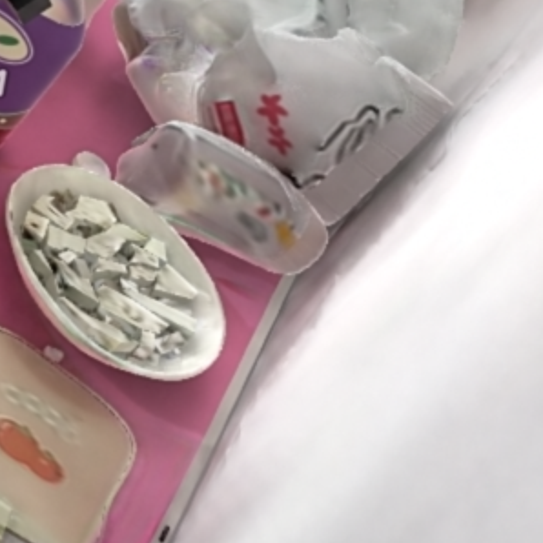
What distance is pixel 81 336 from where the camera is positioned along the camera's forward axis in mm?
1276

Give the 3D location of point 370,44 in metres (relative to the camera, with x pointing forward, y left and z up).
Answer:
(1.570, -0.089, 0.202)

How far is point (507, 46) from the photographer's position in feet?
5.340

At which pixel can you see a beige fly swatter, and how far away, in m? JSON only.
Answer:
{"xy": [30, 414], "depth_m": 1.248}

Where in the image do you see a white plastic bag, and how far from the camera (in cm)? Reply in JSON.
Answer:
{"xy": [319, 75], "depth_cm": 153.5}

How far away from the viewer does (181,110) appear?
154.0 centimetres

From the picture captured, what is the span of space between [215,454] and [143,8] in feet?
1.372

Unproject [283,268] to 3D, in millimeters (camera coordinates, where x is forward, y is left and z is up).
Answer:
(1555, -10, 2)

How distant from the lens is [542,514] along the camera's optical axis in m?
0.756

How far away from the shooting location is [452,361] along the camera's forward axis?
102.9 centimetres

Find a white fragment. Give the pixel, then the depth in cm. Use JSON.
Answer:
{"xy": [99, 243], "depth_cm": 137.9}

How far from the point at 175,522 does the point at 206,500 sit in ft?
0.096

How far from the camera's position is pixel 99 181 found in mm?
1429

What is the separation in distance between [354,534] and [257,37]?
2.251ft

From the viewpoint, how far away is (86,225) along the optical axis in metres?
1.393

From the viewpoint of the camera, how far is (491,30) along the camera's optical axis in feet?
5.804
